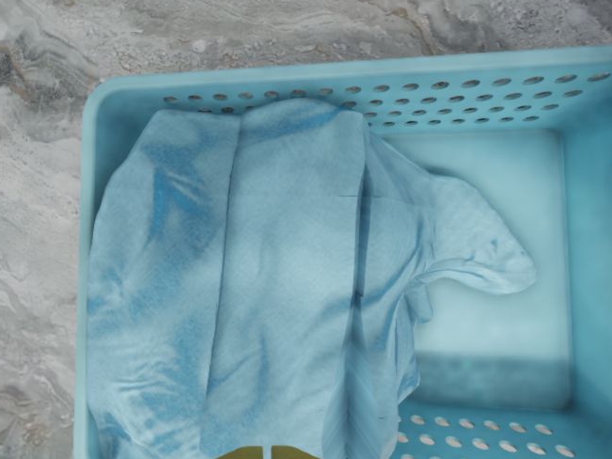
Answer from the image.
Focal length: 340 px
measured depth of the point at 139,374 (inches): 6.2
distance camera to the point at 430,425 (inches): 8.8
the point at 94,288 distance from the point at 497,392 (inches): 10.0
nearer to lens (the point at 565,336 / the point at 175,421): point at 175,421
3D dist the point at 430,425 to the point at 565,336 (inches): 4.2
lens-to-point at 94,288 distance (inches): 6.2
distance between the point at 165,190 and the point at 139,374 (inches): 3.5
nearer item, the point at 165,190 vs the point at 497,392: point at 165,190
